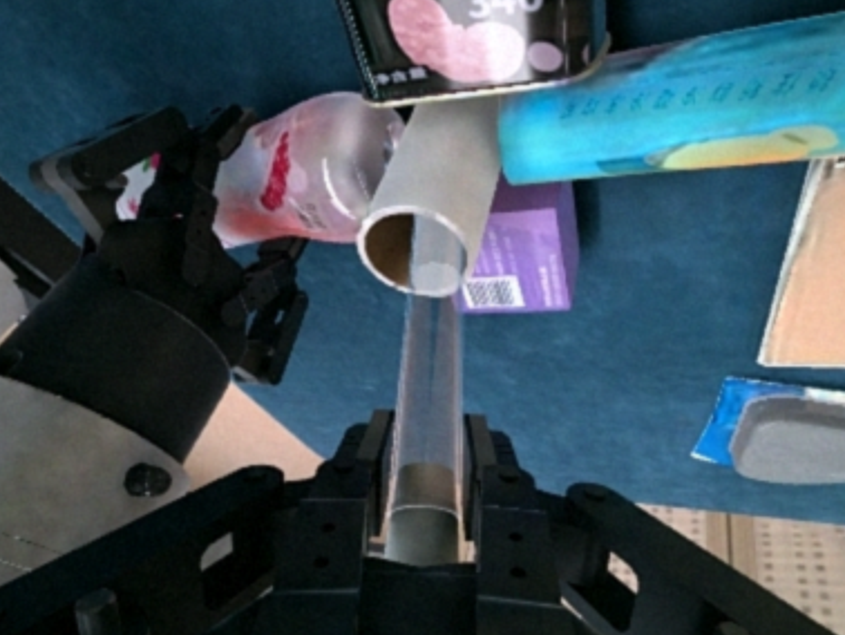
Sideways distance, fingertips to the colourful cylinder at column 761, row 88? 11.2 centimeters to the right
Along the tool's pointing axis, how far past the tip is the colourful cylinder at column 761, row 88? 5.3 centimeters
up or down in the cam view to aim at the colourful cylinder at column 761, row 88 Up
